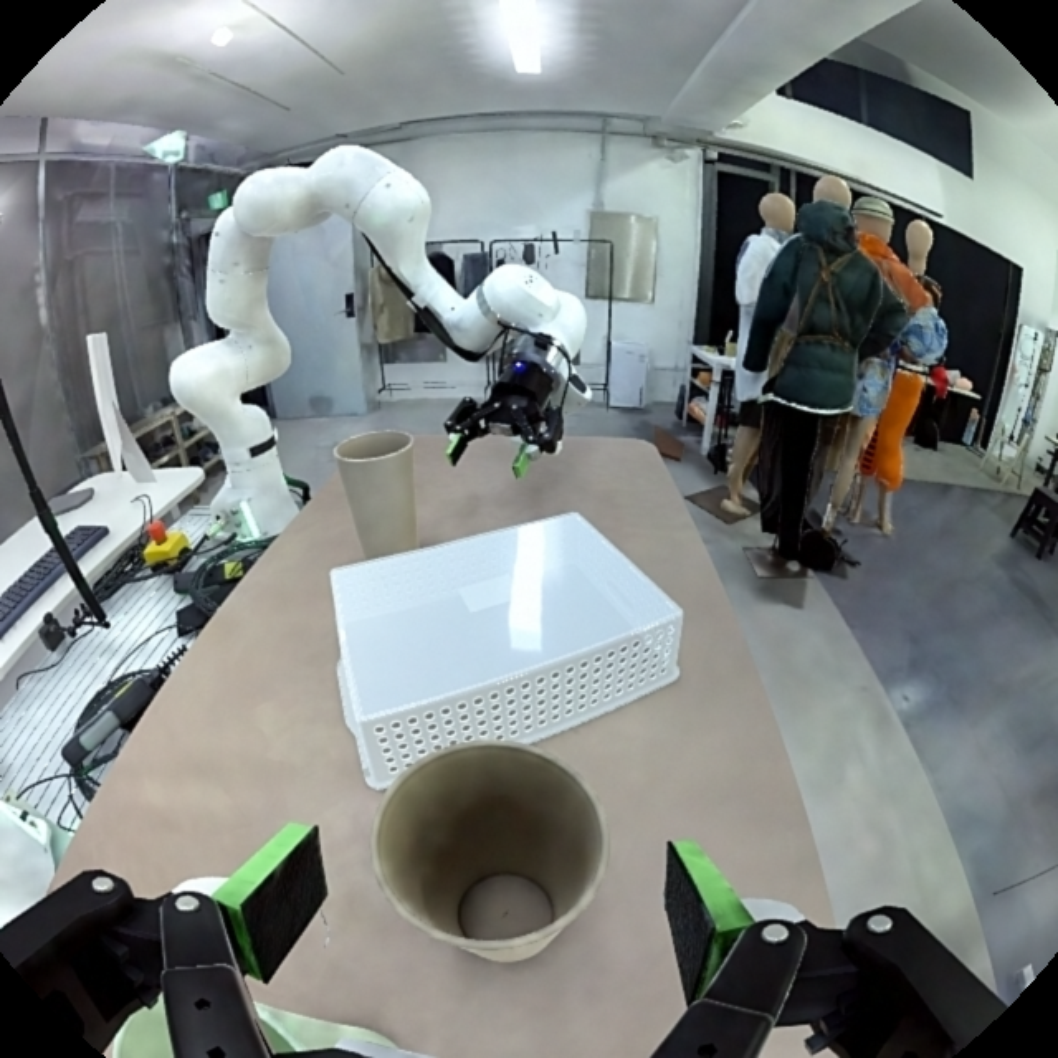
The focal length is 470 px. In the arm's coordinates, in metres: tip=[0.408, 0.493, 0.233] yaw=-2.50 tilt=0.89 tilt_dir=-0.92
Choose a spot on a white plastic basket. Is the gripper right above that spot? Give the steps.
White plastic basket: pixel (402, 612)
Where the gripper would land: (513, 946)
Error right in the image ≈ -0.095 m
Error up in the image ≈ 0.238 m
Image right, in the arm's axes = (cos(yaw), sin(yaw)) = (cos(-2.50), sin(-2.50)) = (-0.801, -0.598)
Image up, in the arm's axes = (-sin(yaw), cos(yaw)) = (0.598, -0.801)
Move = error right · image right + error up · image up = -0.095 · (-0.801, -0.598) + 0.238 · (0.598, -0.801) = (0.218, -0.134) m
Target = tip + move = (0.408, 0.493) + (0.218, -0.134) = (0.626, 0.359) m
Distance to move = √(0.218² + (-0.134)²) = 0.256 m
Lined up (within 0.02 m)? 0.256 ≥ 0.02, so no
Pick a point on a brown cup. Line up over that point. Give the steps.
Brown cup: pixel (485, 886)
Where the gripper would land: (513, 946)
Error right in the image ≈ -0.019 m
Error up in the image ≈ 0.042 m
Image right, in the arm's axes = (cos(yaw), sin(yaw)) = (cos(-2.50), sin(-2.50)) = (-0.801, -0.598)
Image up, in the arm's axes = (-sin(yaw), cos(yaw)) = (0.598, -0.801)
Move = error right · image right + error up · image up = -0.019 · (-0.801, -0.598) + 0.042 · (0.598, -0.801) = (0.040, -0.022) m
Target = tip + move = (0.408, 0.493) + (0.040, -0.022) = (0.448, 0.471) m
Distance to move = √(0.040² + (-0.022)²) = 0.046 m
Lined up before the move (within 0.02 m)? 0.046 ≥ 0.02, so no
